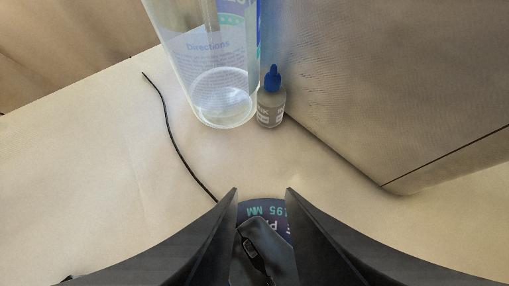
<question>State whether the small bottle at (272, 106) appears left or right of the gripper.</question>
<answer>right</answer>
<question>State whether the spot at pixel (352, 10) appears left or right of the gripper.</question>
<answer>right</answer>
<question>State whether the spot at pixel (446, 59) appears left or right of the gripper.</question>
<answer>right</answer>
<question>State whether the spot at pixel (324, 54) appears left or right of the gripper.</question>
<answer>right</answer>
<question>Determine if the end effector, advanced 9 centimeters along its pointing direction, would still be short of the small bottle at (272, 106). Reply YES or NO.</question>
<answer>YES</answer>
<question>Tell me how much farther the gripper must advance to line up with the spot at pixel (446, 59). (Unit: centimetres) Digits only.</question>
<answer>4.4</answer>
